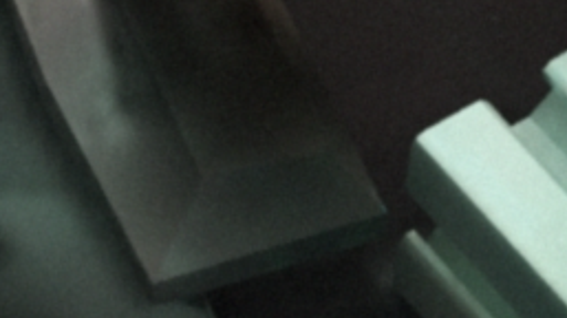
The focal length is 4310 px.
> How far is pixel [232, 199] from where the picture was taken?
About 0.406 m
> Say the depth of pixel [221, 261].
About 0.408 m
> Give me the depth of pixel [197, 252].
About 0.406 m
> What is the Euclidean distance between pixel [252, 219] and pixel [475, 118]?
About 0.026 m
> How far back from the lens is pixel [252, 219]?
About 0.407 m
> What's the distance between pixel [232, 199] and pixel [71, 310]?
About 0.019 m
